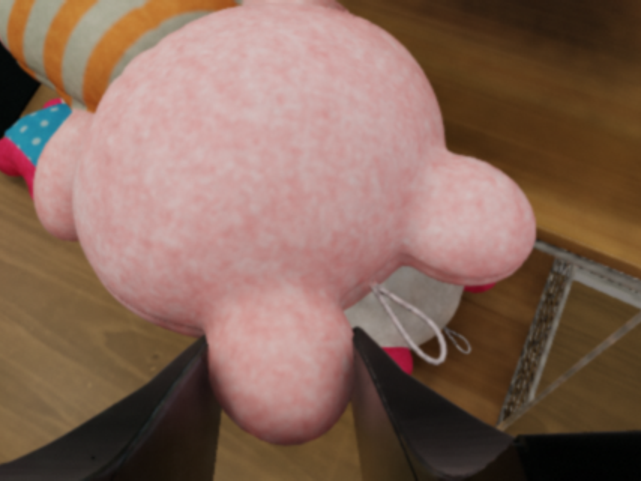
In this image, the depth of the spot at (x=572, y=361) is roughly 0.461 m.
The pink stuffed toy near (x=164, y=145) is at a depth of 0.128 m.
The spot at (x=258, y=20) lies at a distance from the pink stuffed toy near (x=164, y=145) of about 0.043 m.
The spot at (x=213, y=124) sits 0.126 m from the camera.
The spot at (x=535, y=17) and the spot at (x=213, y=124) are 0.224 m apart.
